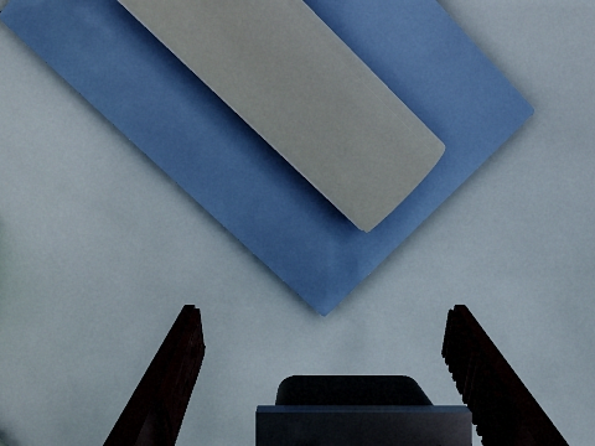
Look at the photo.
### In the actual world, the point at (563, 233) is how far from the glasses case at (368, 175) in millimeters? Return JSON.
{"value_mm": 123}

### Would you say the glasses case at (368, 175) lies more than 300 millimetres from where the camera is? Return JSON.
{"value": false}

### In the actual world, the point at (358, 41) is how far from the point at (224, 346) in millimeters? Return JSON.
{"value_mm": 173}

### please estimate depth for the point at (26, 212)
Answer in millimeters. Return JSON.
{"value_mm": 216}

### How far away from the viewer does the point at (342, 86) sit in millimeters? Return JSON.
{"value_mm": 165}

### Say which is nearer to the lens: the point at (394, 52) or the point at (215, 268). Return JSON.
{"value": "point at (394, 52)"}

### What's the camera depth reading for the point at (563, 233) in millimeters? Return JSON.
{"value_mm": 213}

